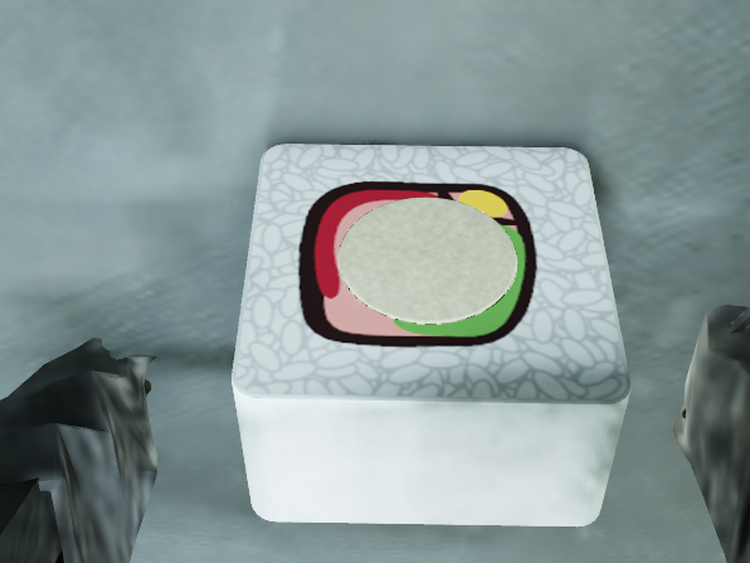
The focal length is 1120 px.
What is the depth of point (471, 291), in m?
0.11
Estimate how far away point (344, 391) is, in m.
0.10
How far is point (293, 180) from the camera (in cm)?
12.4
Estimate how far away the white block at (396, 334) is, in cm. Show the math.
Real span: about 3.7 cm
Endpoints: (238, 332), (621, 337)
Span in pixels = sqrt((621 - 238)^2 + (337 - 332)^2) = 383 px
Distance from the camera = focal length * real span / span in pixels = 1120 * 3.7 / 383 = 10.8 cm
